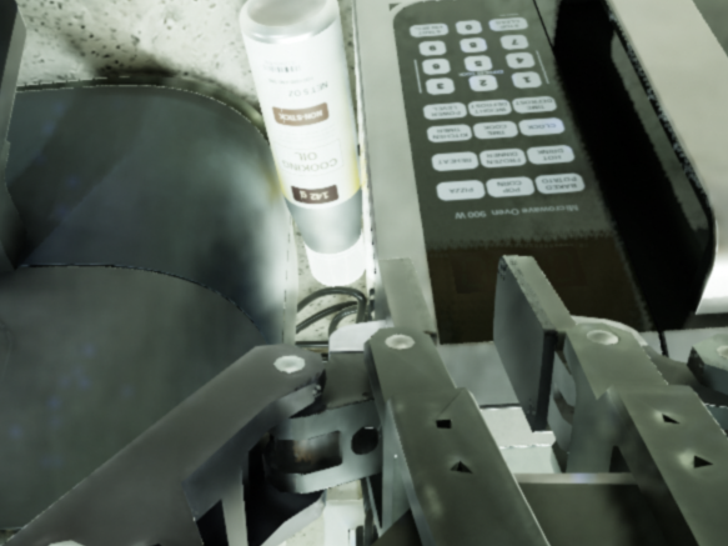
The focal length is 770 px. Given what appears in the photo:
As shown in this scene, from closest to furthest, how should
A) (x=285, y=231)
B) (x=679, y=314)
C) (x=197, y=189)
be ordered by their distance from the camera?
1. (x=679, y=314)
2. (x=197, y=189)
3. (x=285, y=231)

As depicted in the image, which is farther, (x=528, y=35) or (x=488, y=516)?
(x=528, y=35)

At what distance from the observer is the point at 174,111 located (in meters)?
0.44

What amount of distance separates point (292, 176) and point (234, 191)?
5.0 centimetres

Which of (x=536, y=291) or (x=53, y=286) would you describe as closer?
(x=536, y=291)

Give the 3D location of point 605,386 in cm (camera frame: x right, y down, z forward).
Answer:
(3.5, 1.6, 11.3)

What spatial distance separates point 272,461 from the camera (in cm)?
12.4

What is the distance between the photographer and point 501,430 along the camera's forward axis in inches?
10.01

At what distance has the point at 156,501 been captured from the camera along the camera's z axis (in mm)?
89

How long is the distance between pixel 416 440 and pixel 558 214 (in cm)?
20.9

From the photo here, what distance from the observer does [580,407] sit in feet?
0.39

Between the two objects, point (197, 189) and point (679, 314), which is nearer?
point (679, 314)

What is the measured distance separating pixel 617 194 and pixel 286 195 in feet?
0.81

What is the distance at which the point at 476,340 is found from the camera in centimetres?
25.2

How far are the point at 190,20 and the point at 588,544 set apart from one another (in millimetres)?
416

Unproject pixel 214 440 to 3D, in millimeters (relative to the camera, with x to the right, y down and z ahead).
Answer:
(-20, 22, 101)

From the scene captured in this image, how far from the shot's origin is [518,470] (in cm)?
27.9

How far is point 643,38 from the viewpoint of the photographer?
0.29 m

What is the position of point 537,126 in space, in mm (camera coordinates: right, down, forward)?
(71, -60, 321)

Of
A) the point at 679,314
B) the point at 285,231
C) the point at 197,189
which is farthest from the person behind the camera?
the point at 285,231

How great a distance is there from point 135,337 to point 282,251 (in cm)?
15.9

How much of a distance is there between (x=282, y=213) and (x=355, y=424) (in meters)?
0.39

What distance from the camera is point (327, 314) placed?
63.8cm
